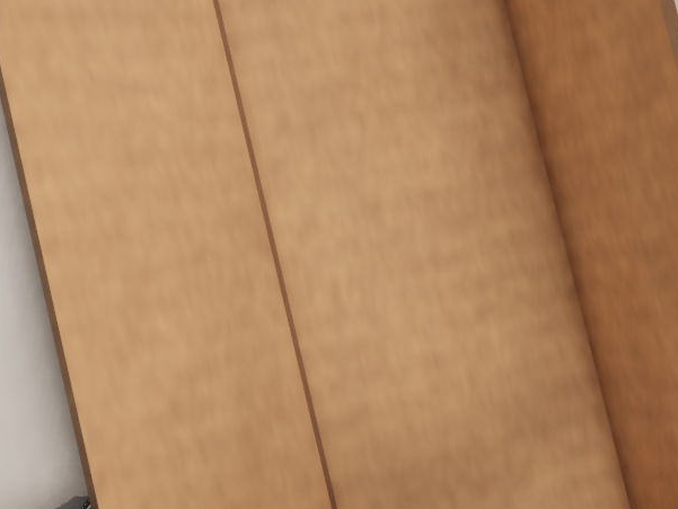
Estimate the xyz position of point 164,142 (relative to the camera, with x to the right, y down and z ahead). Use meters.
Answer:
(-0.024, -0.016, 0.120)

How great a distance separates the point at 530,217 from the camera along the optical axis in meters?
0.14

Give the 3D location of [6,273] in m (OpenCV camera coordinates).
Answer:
(-0.046, 0.003, 0.120)

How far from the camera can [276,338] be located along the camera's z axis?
0.13m

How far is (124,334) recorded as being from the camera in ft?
0.37

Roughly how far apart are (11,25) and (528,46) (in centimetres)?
7.8

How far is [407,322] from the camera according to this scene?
0.13m

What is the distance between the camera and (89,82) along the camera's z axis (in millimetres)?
115

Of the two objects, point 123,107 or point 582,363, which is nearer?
point 123,107

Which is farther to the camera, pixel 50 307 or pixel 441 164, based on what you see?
pixel 441 164

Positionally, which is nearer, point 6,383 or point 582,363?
point 6,383

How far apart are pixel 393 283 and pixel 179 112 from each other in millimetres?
41

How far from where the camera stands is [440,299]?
134 millimetres

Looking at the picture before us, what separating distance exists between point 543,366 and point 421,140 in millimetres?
41

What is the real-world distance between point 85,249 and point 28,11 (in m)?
0.03

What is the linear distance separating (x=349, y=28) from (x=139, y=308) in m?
0.06

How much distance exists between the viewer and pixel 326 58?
0.13 meters

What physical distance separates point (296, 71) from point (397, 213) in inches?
1.06

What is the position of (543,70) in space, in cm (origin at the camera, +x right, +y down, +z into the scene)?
(3.3, -2.9, 13.5)

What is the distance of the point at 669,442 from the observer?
126mm

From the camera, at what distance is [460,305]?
13.5cm
